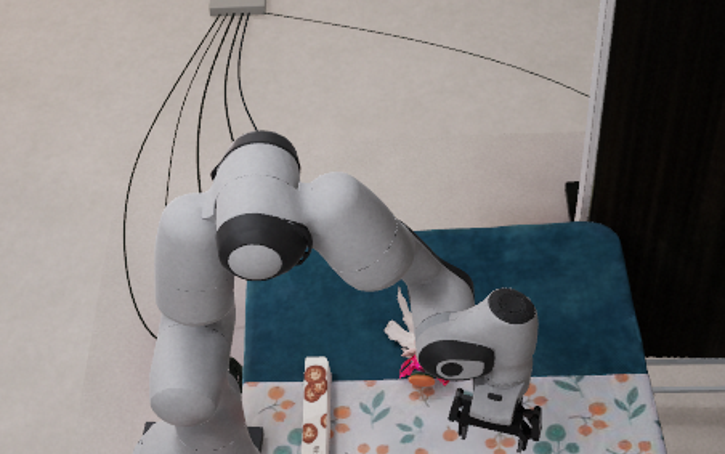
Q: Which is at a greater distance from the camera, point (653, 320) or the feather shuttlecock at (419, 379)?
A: I think point (653, 320).
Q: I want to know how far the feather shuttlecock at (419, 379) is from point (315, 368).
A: Around 0.18 m.
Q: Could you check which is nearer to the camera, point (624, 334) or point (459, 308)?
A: That's point (459, 308).
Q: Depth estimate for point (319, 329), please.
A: I'd say 2.41 m.
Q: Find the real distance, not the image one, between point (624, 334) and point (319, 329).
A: roughly 0.55 m
